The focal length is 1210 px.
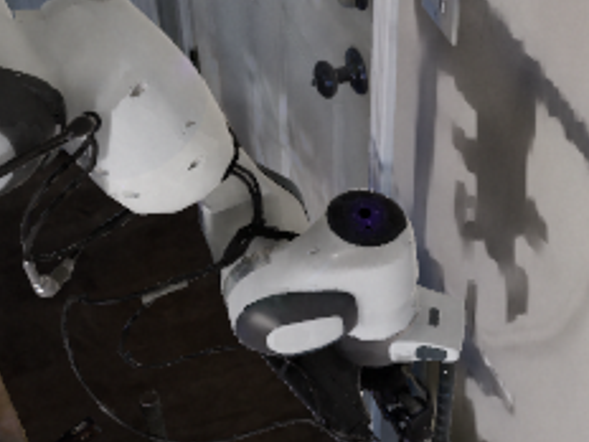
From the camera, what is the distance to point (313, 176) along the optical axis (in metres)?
2.083

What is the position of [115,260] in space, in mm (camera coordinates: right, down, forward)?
(-390, 88, 2723)

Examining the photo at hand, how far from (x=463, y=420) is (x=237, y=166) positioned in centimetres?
73.9

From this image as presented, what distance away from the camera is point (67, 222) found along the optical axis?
9.204ft

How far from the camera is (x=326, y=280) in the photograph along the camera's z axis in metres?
1.059

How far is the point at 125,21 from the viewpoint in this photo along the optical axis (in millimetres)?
834

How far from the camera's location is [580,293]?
120.6cm

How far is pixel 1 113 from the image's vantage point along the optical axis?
0.757 metres

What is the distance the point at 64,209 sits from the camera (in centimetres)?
283.3

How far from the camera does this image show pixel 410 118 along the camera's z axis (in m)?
1.530

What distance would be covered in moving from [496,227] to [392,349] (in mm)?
288

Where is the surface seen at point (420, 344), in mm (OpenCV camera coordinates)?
(119, 117, 1140)

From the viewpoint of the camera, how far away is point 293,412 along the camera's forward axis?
2428 mm

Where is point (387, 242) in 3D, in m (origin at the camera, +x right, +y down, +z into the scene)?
(0.080, 0.019, 1.045)
